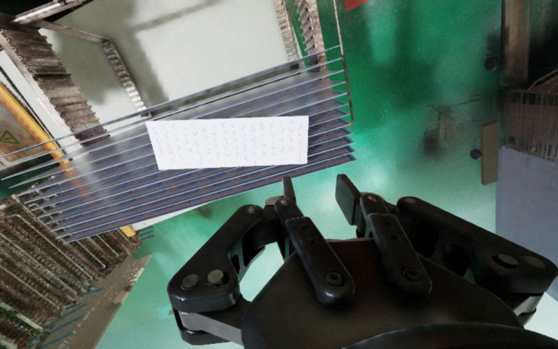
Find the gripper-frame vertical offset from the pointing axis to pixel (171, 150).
Down by 1.5 cm.

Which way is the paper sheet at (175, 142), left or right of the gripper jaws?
Left.

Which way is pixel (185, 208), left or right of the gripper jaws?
Left.

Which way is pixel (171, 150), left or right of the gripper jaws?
Left.

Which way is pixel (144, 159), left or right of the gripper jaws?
Left.

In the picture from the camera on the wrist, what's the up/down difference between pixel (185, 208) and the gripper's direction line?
Down by 11.1 cm.

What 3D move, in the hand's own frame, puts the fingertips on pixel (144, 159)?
Left by 23.8 cm, down by 4.4 cm, forward by 19.8 cm.

